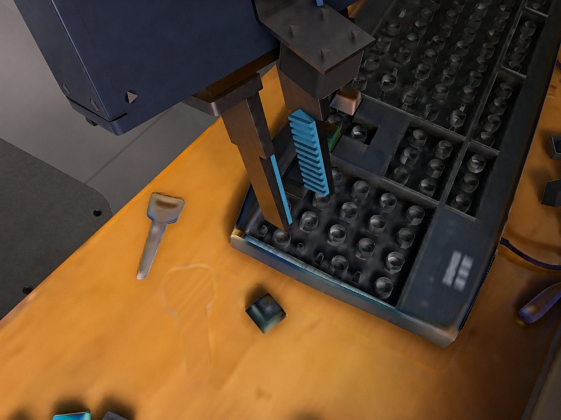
**How far away from the viewer does the single black keycap located at column 263, row 314 sit? [cm]**
29.1 centimeters

**Looking from the camera, how much further away is the purple handle located at column 532, row 307 than the spot at pixel column 301, row 106? [cm]**
5.1 centimeters

**quick q: the spot at pixel column 541, row 83 farther from cam than the key located at column 165, row 205? Yes or no?**
yes

**Estimate the camera's range to the cable located at column 551, row 267. [cm]**
33.0 centimeters

**Depth estimate for the spot at pixel column 396, row 205, please. [cm]**
33.7 centimeters

**What's the range from the camera to the spot at pixel column 329, row 83? [cm]**
19.2 centimeters

